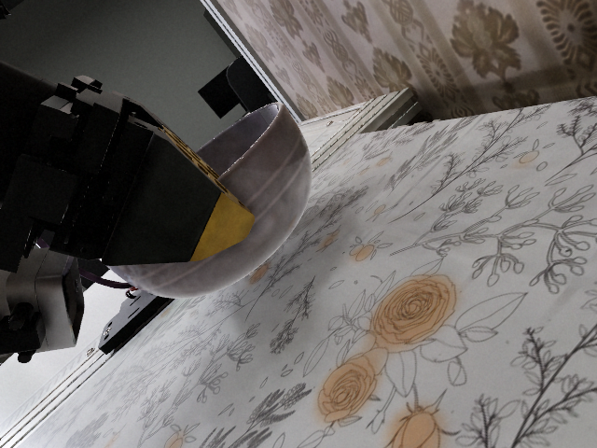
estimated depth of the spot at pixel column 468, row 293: 15.7 centimetres
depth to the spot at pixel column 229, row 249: 22.3 centimetres
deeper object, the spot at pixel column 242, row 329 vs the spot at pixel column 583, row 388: the spot at pixel column 242, row 329
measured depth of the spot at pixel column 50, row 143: 14.1 centimetres
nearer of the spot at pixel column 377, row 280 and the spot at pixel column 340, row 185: the spot at pixel column 377, row 280
